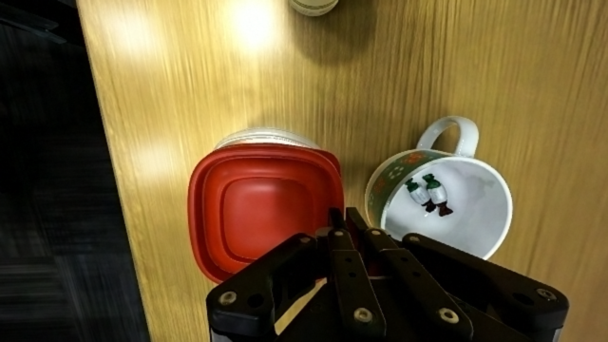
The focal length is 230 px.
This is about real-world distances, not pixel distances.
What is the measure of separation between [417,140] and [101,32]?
0.370 meters

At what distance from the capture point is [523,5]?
0.809 feet

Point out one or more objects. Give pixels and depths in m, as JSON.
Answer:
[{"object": "wrapped mint", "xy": [418, 197], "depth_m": 0.274}]

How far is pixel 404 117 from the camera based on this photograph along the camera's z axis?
27.2 cm

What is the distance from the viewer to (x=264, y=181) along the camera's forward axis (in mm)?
165

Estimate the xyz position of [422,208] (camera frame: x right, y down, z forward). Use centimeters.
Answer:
(15.0, 4.8, 29.1)

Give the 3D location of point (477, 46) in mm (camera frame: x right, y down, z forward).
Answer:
(192, -138, 255)

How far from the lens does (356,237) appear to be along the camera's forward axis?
13.7cm

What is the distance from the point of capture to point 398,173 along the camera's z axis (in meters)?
0.211

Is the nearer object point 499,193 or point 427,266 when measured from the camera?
point 427,266

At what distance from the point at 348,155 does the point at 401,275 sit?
0.673 feet

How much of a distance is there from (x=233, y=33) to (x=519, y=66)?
0.322 m

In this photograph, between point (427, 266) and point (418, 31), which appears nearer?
point (427, 266)

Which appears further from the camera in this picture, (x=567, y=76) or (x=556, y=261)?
(x=556, y=261)

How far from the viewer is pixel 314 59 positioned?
0.254 m

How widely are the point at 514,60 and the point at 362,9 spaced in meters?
0.182

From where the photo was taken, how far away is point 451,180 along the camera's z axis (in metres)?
0.269

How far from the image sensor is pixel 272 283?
0.304 feet
